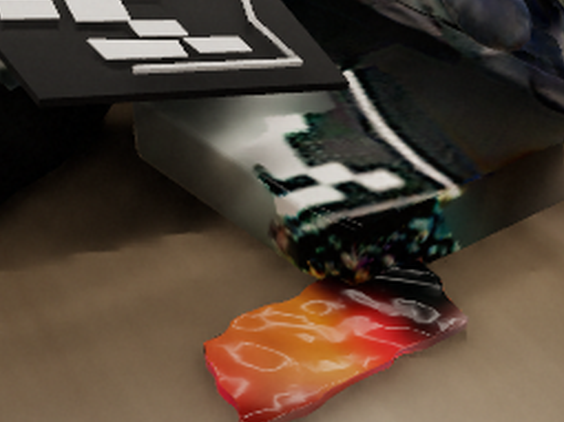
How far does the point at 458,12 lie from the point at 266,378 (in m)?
0.114

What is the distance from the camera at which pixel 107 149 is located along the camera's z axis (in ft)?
1.252

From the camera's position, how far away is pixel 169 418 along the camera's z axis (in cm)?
29.1

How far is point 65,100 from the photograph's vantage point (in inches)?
10.82

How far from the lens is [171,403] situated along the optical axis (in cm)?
29.5

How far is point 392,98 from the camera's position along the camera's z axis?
36.4cm

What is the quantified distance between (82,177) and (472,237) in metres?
0.107

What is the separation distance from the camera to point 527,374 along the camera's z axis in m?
0.304

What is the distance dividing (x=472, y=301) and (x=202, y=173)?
0.079m

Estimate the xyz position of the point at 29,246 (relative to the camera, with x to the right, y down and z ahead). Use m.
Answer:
(-0.064, 0.009, 0.343)

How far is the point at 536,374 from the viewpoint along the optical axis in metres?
0.304

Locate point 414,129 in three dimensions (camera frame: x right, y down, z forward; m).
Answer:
(0.035, -0.021, 0.351)

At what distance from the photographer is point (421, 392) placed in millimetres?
299
